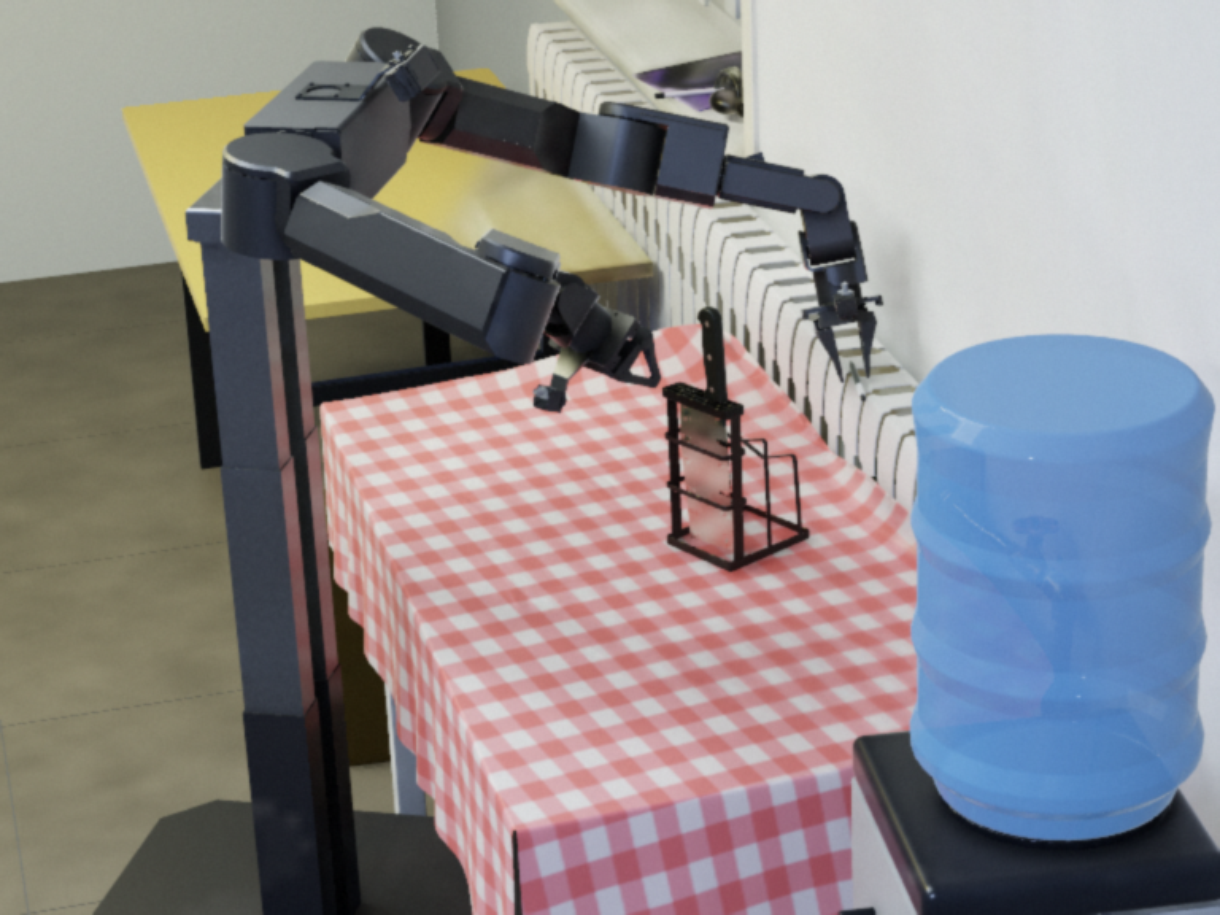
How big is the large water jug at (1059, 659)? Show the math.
Real size ~ 46.2 cm
Edge pixels: (1057, 840), (1064, 333)
Size in pixels = sqrt((1064 - 1057)**2 + (840 - 333)**2) = 507 px
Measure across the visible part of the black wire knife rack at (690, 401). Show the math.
Real size ~ 15.7 cm
Edge pixels: (670, 477), (798, 473)
Size in pixels = sqrt((798 - 670)**2 + (477 - 473)**2) = 128 px
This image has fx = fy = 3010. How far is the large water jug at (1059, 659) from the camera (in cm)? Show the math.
Depth = focal length * real size / size in pixels = 3010 * 46.2 / 507 = 274.3 cm
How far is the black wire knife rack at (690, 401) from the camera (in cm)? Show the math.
Depth = focal length * real size / size in pixels = 3010 * 15.7 / 128 = 369.2 cm
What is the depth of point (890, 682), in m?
3.36
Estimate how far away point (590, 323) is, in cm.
332.7
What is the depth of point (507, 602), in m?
3.58
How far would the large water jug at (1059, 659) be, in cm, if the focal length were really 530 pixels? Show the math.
Depth = focal length * real size / size in pixels = 530 * 46.2 / 507 = 48.3 cm
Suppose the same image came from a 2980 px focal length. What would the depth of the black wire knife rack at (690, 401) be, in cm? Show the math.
Depth = focal length * real size / size in pixels = 2980 * 15.7 / 128 = 365.5 cm
